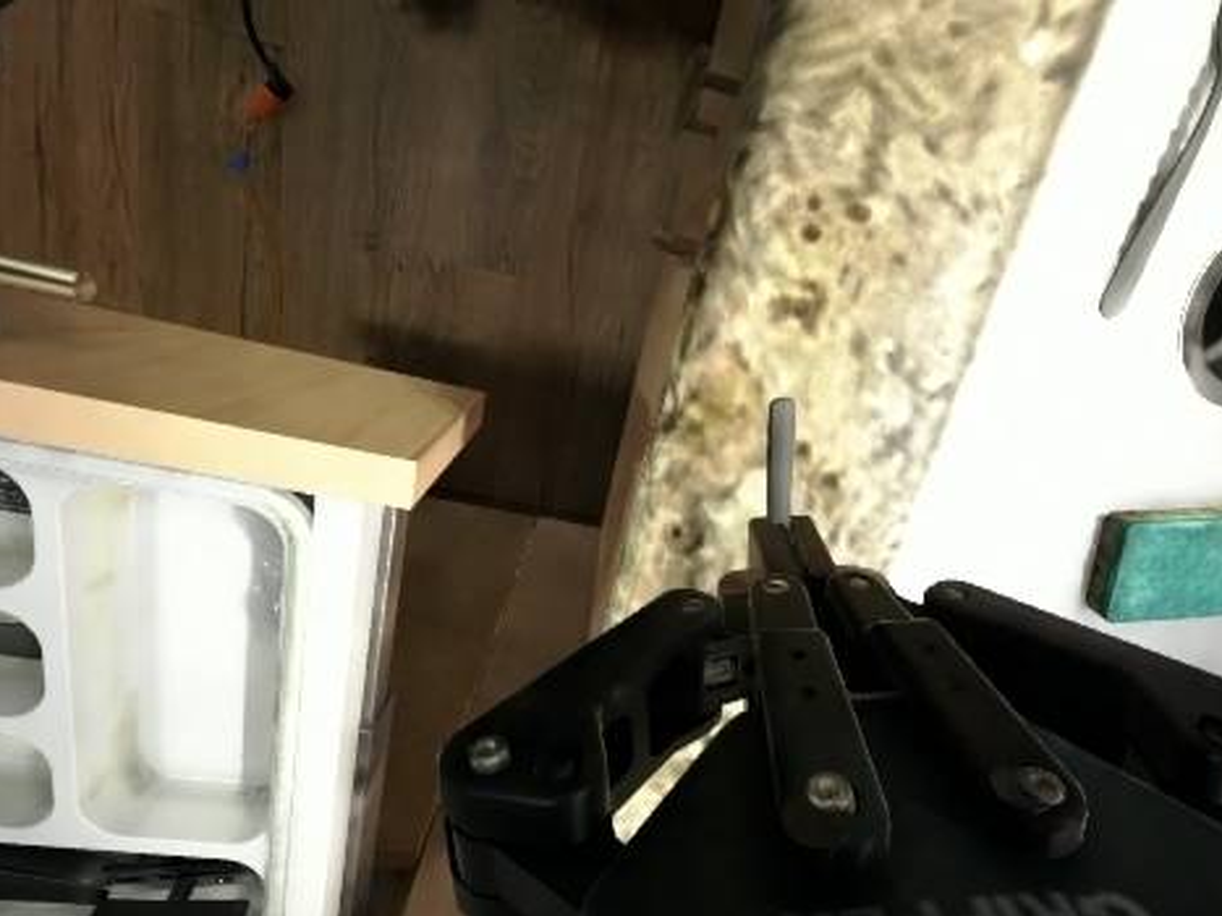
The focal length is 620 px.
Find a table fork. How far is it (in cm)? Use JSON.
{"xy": [1142, 244], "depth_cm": 32.8}
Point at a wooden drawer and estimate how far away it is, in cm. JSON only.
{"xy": [365, 430], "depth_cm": 23.4}
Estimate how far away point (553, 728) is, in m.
0.088
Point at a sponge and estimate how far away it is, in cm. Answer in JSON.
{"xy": [1142, 553], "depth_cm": 37.7}
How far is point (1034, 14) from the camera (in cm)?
16.0
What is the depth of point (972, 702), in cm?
8.7
